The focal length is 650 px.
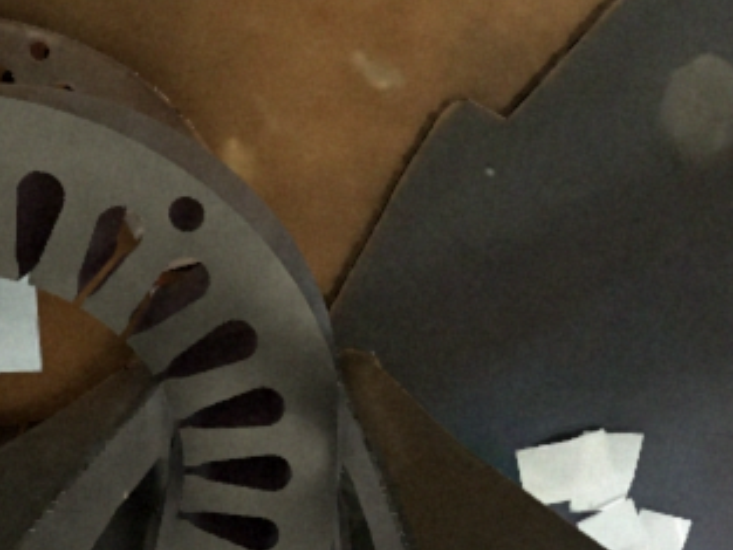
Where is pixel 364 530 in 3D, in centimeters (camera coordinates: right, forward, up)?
(-0.1, 7.6, -2.9)

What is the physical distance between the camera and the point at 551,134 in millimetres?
186

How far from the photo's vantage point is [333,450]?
7.9cm

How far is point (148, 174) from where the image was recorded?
6.6 centimetres

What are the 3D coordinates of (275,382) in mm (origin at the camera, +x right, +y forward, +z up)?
(-11, 75, -12)

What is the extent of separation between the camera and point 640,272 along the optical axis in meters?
0.207

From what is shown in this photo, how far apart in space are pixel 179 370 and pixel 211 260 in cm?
1.5

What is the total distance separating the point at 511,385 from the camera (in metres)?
0.204

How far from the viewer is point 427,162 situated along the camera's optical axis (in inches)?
7.00

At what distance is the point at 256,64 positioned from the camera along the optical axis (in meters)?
0.161

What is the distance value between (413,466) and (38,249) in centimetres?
5.0

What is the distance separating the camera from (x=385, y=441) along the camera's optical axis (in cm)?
5.7

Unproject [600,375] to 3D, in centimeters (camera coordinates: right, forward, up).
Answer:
(7.1, 21.3, -3.1)

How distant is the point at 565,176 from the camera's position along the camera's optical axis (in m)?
0.191

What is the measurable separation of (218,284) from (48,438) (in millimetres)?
24

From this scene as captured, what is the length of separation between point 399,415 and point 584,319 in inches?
6.09
